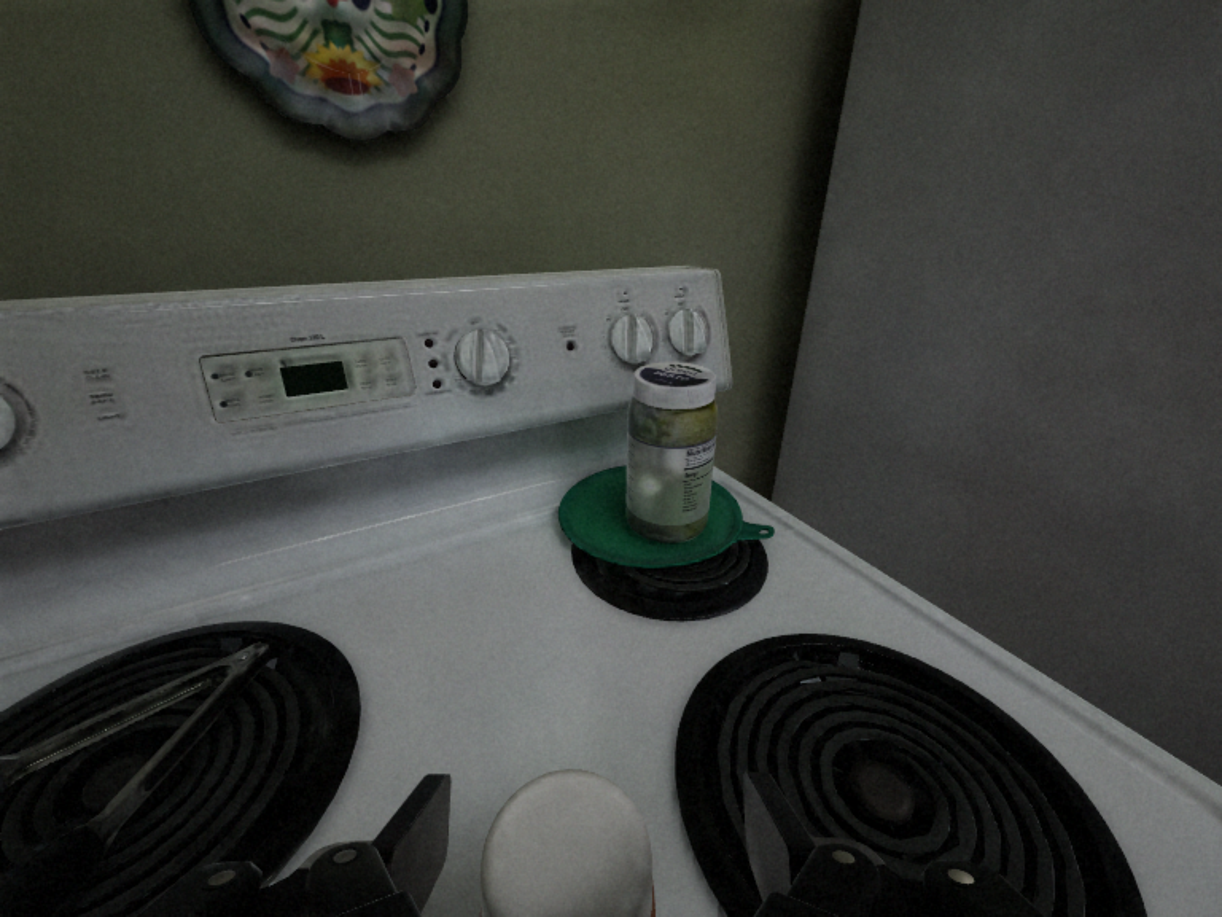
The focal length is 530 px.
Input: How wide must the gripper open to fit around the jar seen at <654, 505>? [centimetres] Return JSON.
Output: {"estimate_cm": 7.9}
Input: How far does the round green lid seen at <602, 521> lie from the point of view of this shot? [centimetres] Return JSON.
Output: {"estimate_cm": 54.7}
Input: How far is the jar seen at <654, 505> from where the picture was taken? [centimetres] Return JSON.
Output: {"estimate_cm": 48.9}
